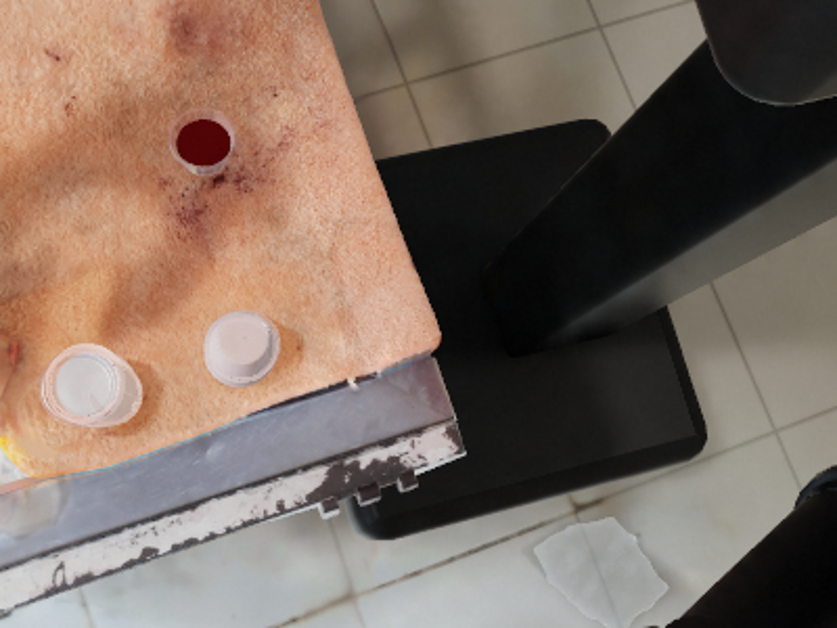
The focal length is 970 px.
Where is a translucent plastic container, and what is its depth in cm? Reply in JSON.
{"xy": [97, 394], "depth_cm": 57.3}
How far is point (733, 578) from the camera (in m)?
0.438
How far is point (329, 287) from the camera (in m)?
0.644
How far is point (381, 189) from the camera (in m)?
0.662
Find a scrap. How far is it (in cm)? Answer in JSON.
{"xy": [580, 559], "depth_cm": 159.7}
